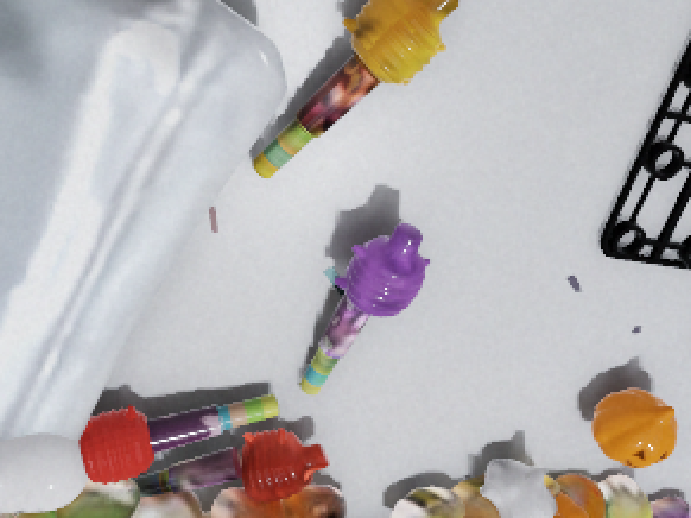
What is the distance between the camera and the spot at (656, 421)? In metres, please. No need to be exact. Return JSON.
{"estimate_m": 0.36}
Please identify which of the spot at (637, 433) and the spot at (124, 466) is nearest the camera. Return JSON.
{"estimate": "spot at (124, 466)"}
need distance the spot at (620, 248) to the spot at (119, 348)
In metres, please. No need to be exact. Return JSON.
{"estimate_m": 0.20}
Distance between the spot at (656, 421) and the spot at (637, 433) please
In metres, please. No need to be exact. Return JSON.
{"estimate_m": 0.01}
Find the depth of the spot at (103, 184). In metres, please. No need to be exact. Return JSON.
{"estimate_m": 0.26}
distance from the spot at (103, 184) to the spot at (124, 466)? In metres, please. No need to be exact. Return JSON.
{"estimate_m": 0.11}
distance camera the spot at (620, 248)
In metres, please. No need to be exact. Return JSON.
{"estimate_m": 0.35}
